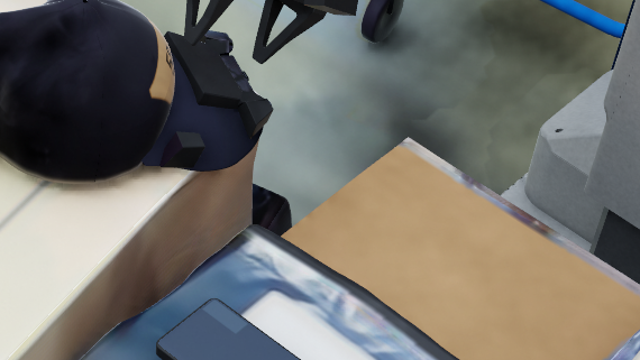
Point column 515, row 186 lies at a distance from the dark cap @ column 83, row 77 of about 0.92 metres.
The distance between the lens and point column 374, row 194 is 1.58 metres.
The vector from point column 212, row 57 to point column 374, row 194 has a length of 0.22 metres.
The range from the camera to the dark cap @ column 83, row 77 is 1.32 metres.
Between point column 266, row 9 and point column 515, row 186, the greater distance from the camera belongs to point column 515, row 186.
